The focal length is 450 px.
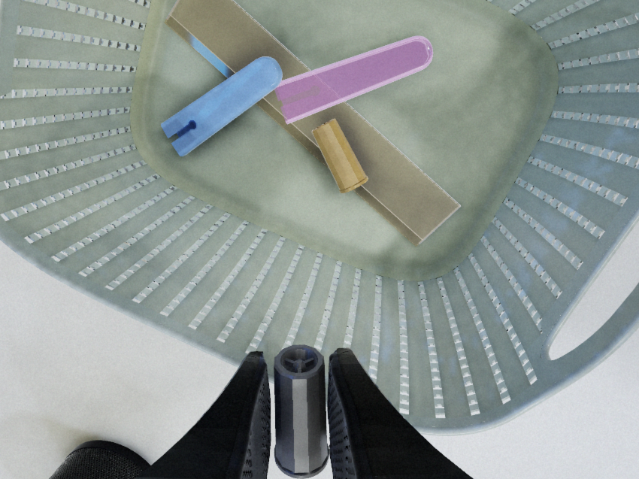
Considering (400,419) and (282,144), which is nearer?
(400,419)

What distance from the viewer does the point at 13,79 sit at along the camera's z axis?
15.6 centimetres

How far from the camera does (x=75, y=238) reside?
171mm

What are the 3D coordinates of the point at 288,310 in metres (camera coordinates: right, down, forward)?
(-0.013, 0.030, 0.187)

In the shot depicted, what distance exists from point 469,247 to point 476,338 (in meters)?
0.050

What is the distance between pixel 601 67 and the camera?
0.159 m

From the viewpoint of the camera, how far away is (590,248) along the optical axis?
0.476 ft

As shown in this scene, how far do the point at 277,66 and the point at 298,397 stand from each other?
0.137 meters

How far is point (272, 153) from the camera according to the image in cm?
21.9

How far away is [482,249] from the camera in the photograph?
207 millimetres

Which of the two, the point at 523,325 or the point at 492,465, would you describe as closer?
the point at 523,325

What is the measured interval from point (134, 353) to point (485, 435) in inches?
8.45

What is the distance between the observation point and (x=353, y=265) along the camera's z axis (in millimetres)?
226

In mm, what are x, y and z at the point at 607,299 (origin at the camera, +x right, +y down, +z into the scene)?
(136, 28, 221)

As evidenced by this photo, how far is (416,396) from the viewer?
16.2 cm

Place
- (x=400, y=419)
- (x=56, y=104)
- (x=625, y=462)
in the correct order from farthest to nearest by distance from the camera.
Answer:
(x=625, y=462)
(x=56, y=104)
(x=400, y=419)

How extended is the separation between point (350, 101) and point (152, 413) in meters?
0.238

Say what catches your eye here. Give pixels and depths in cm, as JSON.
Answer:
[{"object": "green basket", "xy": [370, 4], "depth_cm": 19.0}]
